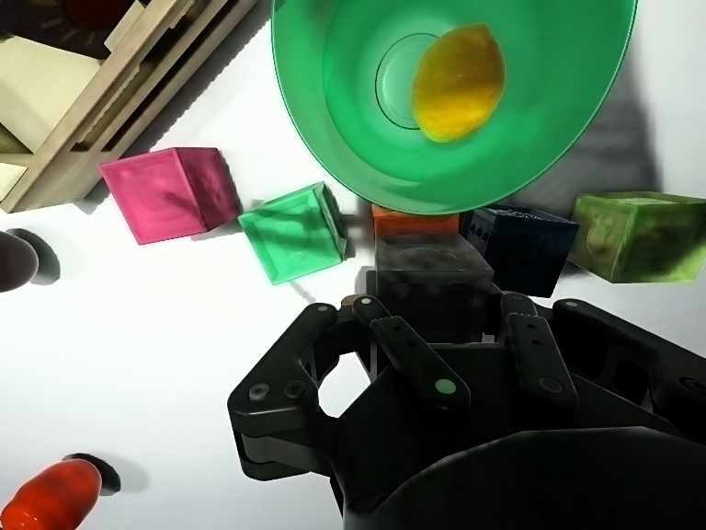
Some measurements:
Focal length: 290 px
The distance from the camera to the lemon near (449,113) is 7 in.
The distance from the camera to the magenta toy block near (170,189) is 7 in.
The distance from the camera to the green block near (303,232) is 8 in.
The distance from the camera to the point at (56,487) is 13 in.
